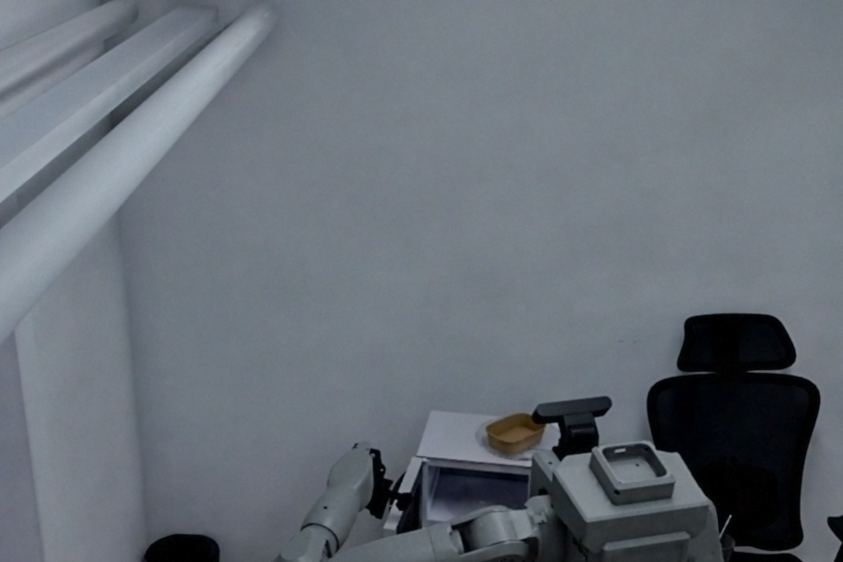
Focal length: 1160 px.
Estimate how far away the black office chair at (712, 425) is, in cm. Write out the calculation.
Physical size ≈ 51.7 cm
Opposite edges: (647, 417), (810, 438)
Apparent size = √((810 - 647)² + (438 - 417)²) = 164 px
Depth = focal length · physical size / apparent size = 1160 · 51.7 / 164 = 365.7 cm
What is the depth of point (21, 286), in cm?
123.1
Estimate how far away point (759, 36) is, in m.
3.321
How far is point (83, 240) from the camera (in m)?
1.451
